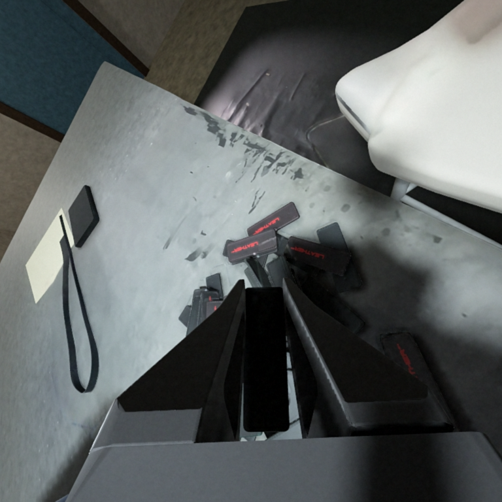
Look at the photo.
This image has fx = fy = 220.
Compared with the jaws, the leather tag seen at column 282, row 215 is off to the right.
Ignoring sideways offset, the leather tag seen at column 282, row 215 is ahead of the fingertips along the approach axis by 13.8 centimeters.
